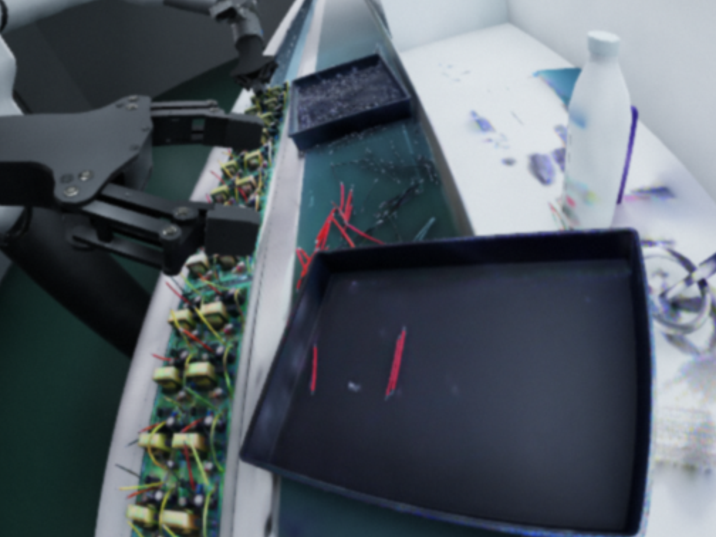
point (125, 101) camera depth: 153 millimetres
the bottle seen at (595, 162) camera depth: 310 millimetres
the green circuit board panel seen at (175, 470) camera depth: 261 millimetres
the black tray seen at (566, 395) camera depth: 179 millimetres
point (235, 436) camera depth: 267 millimetres
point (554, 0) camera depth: 606 millimetres
